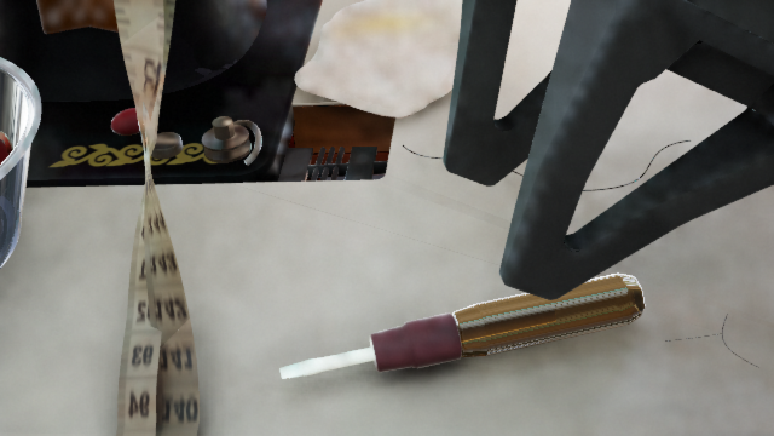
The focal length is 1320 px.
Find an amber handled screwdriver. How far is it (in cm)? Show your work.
Location: (498, 336)
Edges: (280, 373), (643, 294)
Span in the image = √((643 − 280)² + (373 − 294)²) = 371 px
Actual span ≈ 8.7 cm
Depth = focal length × actual span / span in the image = 1320 × 8.7 / 371 = 31.0 cm
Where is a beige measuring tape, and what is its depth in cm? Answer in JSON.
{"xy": [167, 360], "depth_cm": 30.2}
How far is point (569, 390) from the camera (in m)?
0.30
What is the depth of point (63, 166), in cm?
39.4
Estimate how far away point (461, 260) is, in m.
0.34
